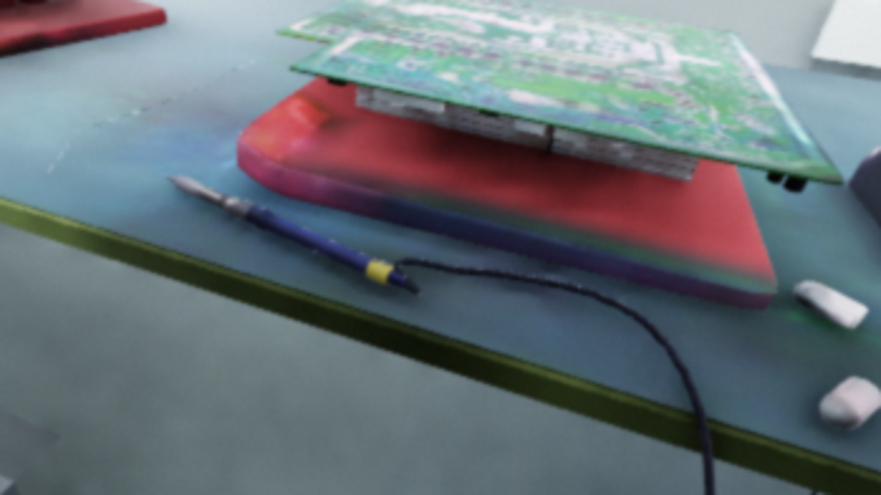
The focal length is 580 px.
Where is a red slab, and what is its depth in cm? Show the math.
Pixel: (417, 188)
Edge pixels: (250, 124), (762, 242)
Size in pixels = sqrt((762 - 250)**2 + (242 - 124)**2) = 525 px
Real size ~ 36.0 cm
Depth = focal length * real size / size in pixels = 580 * 36.0 / 525 = 39.8 cm
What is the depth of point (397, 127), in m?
0.473
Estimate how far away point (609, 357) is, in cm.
29.6
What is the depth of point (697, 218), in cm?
39.4
